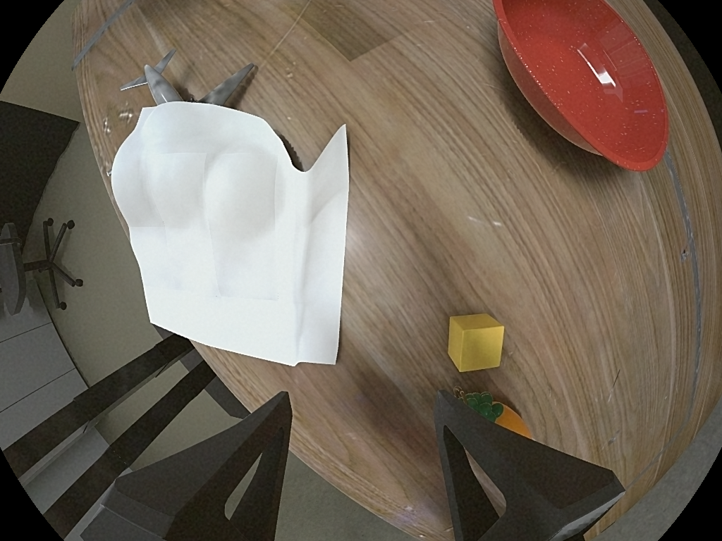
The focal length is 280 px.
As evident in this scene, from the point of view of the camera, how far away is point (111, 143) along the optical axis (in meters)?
0.153

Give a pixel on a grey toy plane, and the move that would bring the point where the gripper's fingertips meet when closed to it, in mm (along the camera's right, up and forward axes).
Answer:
(150, 77), offset (-140, 181, 11)

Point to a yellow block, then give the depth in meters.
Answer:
(473,342), 0.144 meters

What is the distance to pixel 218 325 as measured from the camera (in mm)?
168

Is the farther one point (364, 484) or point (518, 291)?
point (364, 484)

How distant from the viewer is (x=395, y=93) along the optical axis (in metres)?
0.149

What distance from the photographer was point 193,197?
13.1cm

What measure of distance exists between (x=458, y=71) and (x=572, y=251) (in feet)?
0.496

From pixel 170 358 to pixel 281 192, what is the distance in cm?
55.7

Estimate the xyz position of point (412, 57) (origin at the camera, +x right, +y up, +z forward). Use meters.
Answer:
(0.034, 0.142, 0.145)

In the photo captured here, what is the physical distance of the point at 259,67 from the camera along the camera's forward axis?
0.147 m

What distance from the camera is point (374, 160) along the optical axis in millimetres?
156

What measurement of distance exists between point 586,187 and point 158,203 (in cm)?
29.3

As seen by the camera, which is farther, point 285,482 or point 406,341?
point 285,482

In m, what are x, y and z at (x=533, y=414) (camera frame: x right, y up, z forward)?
(0.147, -0.123, 0.182)

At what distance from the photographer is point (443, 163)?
156mm

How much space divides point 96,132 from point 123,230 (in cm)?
131.4

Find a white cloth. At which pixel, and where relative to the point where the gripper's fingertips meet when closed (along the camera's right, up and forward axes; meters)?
(229,184), offset (-0.070, 0.099, 0.028)

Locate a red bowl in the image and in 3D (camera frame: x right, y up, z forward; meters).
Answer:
(577, 88), at (0.171, 0.144, 0.137)

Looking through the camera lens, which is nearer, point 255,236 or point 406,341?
point 255,236

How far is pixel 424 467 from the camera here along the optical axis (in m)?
0.190
